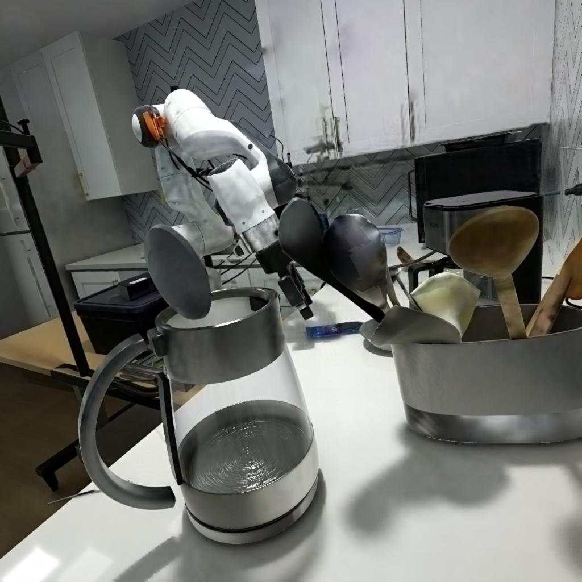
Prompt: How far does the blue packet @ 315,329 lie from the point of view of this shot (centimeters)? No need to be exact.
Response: 83

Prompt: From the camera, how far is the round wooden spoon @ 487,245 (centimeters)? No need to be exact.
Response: 31

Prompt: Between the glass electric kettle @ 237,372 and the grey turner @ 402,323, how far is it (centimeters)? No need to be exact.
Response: 18

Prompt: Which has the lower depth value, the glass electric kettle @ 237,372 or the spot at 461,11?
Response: glass electric kettle @ 237,372

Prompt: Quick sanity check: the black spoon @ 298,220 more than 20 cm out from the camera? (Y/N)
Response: Y

